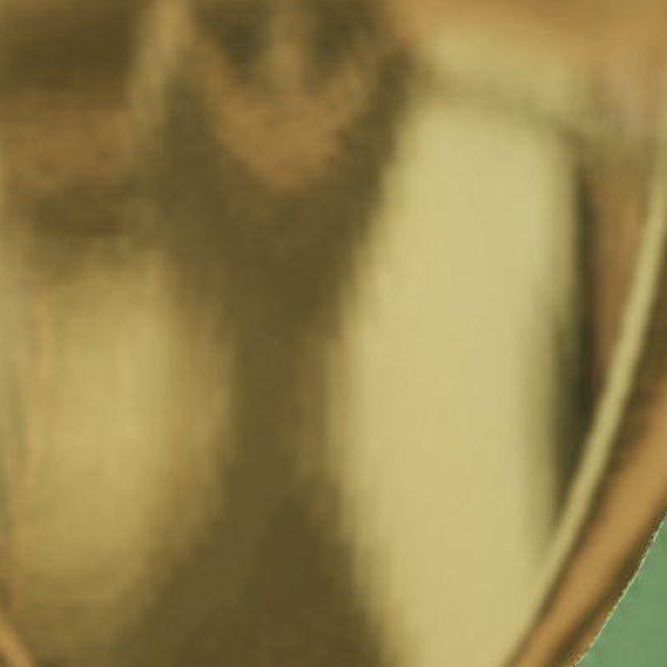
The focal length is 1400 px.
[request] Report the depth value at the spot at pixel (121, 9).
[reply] 6.0 cm
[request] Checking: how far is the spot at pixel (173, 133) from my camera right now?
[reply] 6.2 cm
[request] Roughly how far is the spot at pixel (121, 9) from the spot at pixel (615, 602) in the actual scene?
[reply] 3.3 cm
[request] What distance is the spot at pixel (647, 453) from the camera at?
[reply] 6.0 cm
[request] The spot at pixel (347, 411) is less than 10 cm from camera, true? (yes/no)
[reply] yes
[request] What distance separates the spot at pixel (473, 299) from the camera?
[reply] 6.3 cm
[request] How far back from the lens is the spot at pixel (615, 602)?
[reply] 6.1 cm
